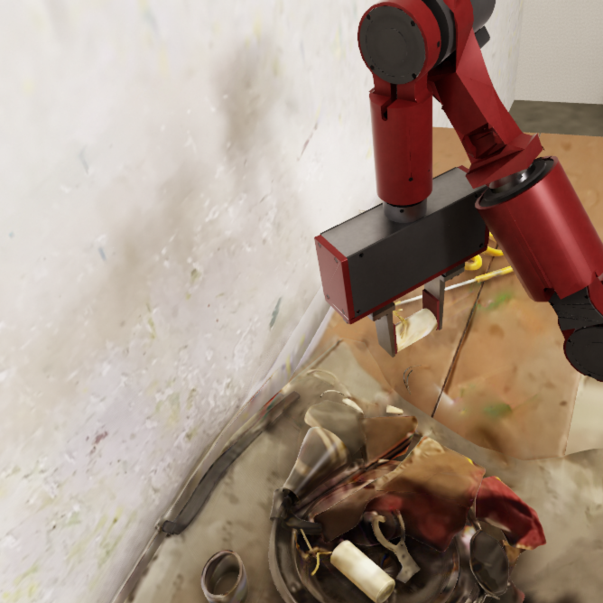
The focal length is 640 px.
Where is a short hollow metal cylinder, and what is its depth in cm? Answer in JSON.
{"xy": [222, 574], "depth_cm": 67.3}
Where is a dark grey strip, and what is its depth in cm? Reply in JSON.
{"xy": [210, 480], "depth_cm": 75.5}
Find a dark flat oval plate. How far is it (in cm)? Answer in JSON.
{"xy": [495, 565], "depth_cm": 60.2}
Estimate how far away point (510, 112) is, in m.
2.294
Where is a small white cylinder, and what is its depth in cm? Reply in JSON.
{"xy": [412, 329], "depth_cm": 64.5}
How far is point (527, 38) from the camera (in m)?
2.188
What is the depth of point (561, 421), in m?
0.771
